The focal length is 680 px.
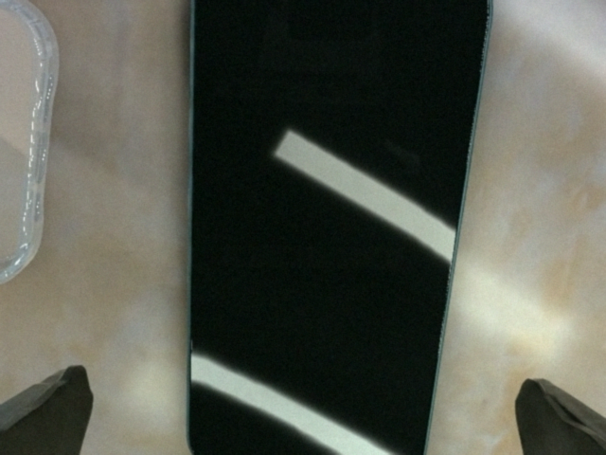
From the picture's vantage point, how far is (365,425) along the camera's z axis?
0.20 meters

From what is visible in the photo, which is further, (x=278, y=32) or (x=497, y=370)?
(x=497, y=370)

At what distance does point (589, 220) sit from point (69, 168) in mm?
142

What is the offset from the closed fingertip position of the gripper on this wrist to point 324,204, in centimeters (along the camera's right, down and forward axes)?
(0.5, -3.4, 3.7)

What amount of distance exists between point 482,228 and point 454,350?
0.124 ft

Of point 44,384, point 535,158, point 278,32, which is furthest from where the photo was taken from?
point 535,158

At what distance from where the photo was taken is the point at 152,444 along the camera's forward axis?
0.21 m

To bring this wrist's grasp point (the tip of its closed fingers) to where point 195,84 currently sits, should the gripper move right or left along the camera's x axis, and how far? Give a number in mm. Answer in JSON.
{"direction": "left", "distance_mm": 26}

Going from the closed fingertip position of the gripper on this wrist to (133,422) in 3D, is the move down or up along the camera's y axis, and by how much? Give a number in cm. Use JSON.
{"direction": "down", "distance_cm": 3.1}

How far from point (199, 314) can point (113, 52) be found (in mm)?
72

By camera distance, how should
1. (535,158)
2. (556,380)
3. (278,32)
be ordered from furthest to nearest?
(556,380) > (535,158) > (278,32)

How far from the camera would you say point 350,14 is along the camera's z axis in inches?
6.27

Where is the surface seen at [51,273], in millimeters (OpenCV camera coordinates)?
(-71, 13, 191)

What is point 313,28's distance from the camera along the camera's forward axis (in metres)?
0.16

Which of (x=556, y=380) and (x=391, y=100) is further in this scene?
(x=556, y=380)

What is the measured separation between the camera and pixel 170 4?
0.17 meters

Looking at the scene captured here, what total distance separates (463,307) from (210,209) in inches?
3.05

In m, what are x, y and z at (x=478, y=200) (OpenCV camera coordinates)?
(0.048, -0.007, 0.185)

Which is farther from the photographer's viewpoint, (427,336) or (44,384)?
(427,336)

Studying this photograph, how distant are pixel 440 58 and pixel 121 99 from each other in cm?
8.2

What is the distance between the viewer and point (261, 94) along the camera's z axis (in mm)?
166

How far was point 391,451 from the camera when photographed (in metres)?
0.20

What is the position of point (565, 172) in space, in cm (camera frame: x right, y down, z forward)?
(7.1, -1.5, 18.3)

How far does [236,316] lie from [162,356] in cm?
3.0

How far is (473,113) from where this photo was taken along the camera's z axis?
0.546ft

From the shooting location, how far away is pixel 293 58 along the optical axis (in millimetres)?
163

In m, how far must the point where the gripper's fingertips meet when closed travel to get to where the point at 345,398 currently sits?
0.06
